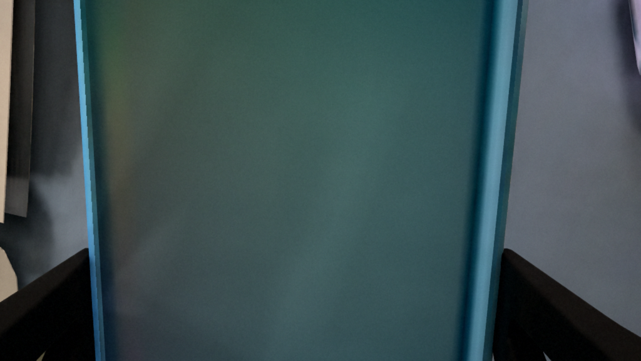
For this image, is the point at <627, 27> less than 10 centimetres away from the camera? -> nope
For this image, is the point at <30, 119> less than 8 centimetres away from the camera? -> nope
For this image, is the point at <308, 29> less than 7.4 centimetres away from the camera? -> nope
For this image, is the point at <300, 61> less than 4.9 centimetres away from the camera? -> nope
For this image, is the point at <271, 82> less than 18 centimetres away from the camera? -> yep
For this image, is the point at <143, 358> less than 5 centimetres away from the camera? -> nope
